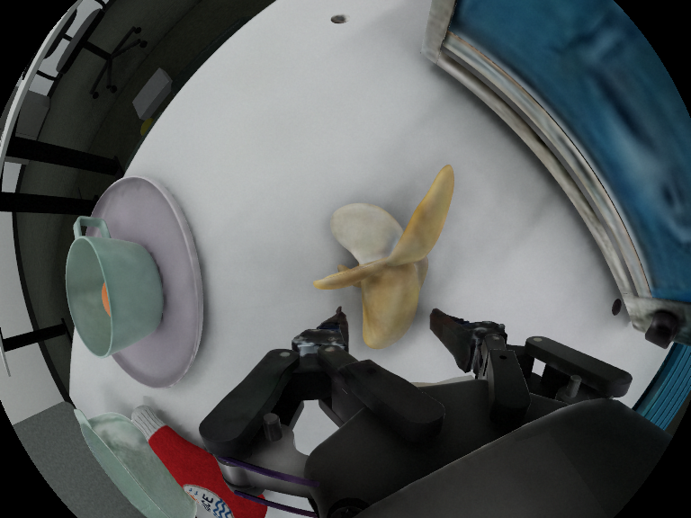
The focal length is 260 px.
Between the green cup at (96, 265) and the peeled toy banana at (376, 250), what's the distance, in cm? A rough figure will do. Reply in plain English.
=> Measured point to point, the green cup at (96, 265) and the peeled toy banana at (376, 250) are 33 cm apart.
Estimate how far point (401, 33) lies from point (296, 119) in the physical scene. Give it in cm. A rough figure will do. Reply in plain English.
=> As the crow flies, point (296, 119) to point (401, 33) is 15 cm.
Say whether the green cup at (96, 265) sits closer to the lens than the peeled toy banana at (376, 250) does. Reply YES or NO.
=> NO.
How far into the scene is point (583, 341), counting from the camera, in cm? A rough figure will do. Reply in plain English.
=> Point (583, 341) lies at roughly 18 cm from the camera.
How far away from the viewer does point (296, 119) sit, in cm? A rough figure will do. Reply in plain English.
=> In this image, the depth of point (296, 119) is roughly 21 cm.
